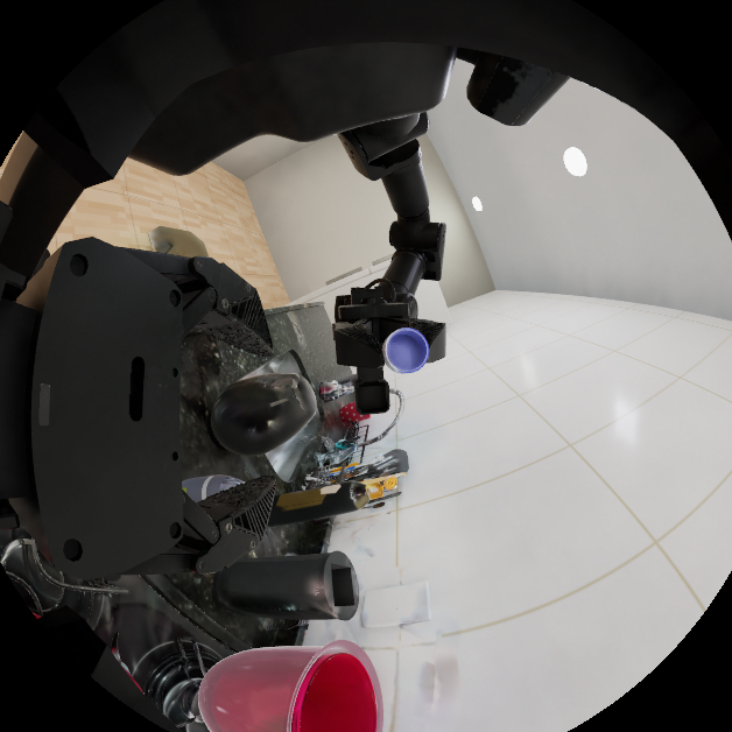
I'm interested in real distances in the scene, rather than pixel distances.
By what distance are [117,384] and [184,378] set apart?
47.7 centimetres

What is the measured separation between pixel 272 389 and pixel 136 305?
387mm

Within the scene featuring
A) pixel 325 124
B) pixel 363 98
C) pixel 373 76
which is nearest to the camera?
pixel 373 76

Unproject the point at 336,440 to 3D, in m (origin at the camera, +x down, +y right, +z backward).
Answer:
(0.277, -0.111, -1.049)

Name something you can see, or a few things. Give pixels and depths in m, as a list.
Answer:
- glossy black container (236, 420): 0.417 m
- translucent pink bowl (282, 667): 0.161 m
- dark grey container (266, 588): 0.287 m

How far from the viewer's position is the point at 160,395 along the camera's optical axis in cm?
6.5

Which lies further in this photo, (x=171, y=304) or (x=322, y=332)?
(x=322, y=332)

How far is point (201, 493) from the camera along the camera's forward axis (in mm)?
234

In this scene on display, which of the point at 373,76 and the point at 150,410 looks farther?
the point at 373,76

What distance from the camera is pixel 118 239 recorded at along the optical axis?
1.155 meters

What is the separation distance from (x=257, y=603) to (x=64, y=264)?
1.422ft

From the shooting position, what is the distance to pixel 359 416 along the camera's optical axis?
115.8cm

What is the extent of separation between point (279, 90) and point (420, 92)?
149 millimetres

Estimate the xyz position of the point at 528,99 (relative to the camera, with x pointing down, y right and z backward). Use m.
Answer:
(-0.234, 0.142, -0.145)

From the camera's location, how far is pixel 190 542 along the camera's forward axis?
0.306 ft

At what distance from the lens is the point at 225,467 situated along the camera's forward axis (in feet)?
1.524

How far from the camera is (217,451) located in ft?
1.514

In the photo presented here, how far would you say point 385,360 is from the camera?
7.54 inches
